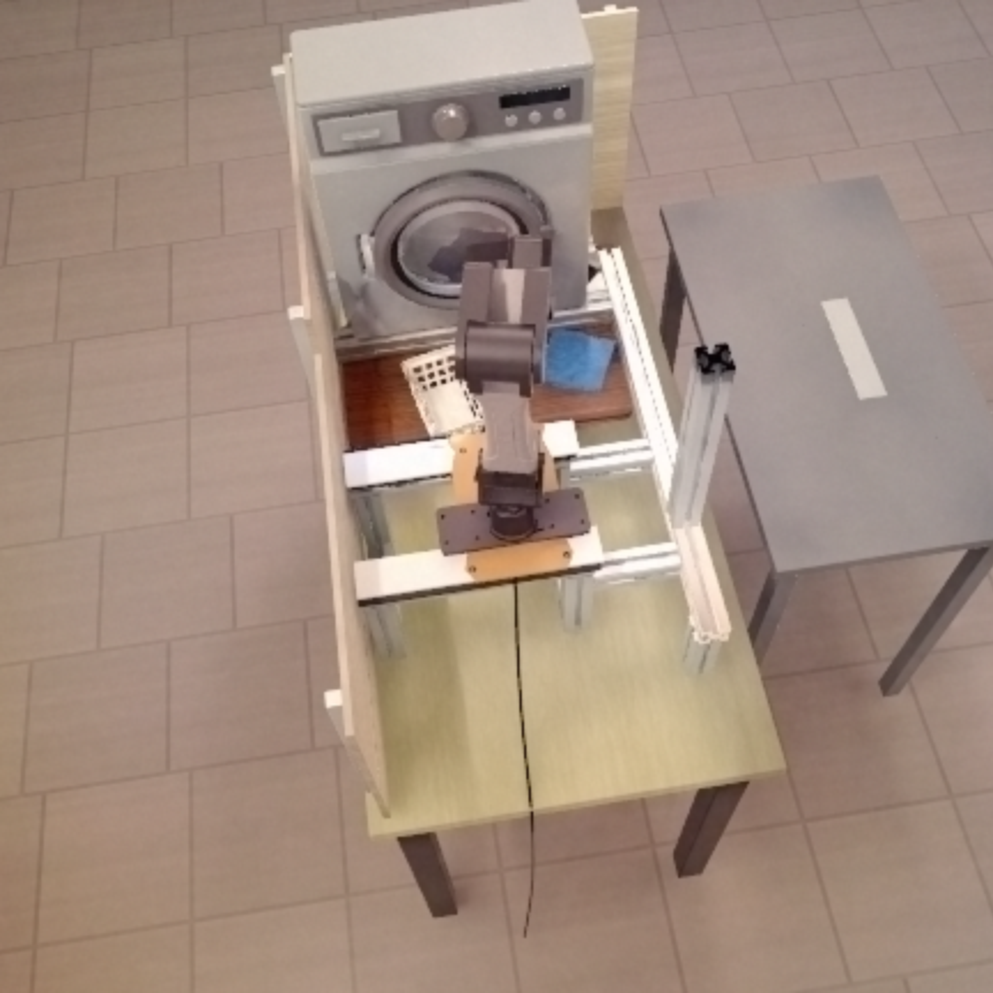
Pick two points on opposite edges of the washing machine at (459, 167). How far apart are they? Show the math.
Physical span ≈ 37.2 cm
Endpoints: (315, 187), (592, 150)
Span in pixels = sqrt((592 - 315)^2 + (187 - 150)^2) = 279 px
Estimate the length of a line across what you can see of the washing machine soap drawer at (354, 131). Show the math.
Physical span ≈ 9.9 cm
Endpoints: (321, 136), (399, 126)
Span in pixels = sqrt((399 - 321)^2 + (136 - 126)^2) = 79 px
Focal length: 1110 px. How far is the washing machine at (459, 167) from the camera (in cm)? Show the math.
Distance from the camera = focal length * physical span / span in pixels = 1110 * 37.2 / 279 = 148.0 cm
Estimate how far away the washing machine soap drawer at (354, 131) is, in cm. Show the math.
Distance from the camera = focal length * physical span / span in pixels = 1110 * 9.9 / 79 = 139.1 cm
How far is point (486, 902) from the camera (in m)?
2.165
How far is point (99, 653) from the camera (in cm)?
247.3
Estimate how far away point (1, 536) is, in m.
2.641
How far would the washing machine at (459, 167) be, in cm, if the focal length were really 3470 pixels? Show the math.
Distance from the camera = focal length * physical span / span in pixels = 3470 * 37.2 / 279 = 462.7 cm
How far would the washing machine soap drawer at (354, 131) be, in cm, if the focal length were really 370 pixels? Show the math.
Distance from the camera = focal length * physical span / span in pixels = 370 * 9.9 / 79 = 46.4 cm
